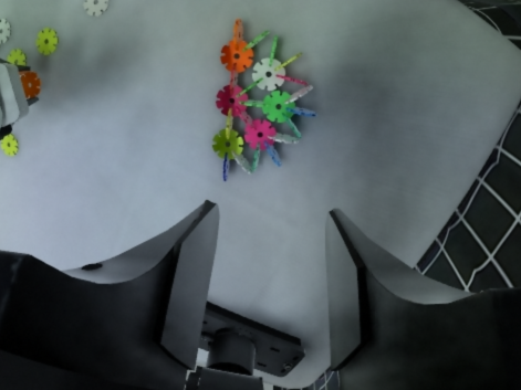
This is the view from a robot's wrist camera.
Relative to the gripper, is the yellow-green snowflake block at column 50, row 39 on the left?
yes
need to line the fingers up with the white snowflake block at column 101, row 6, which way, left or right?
left
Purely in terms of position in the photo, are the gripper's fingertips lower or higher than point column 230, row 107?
lower
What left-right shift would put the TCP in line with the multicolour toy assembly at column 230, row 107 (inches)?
left by 1.8in
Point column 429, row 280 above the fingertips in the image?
no
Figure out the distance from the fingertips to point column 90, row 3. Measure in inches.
about 12.9in
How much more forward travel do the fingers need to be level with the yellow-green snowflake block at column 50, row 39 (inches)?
about 9.4in
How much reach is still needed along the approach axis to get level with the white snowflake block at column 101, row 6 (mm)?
about 255mm
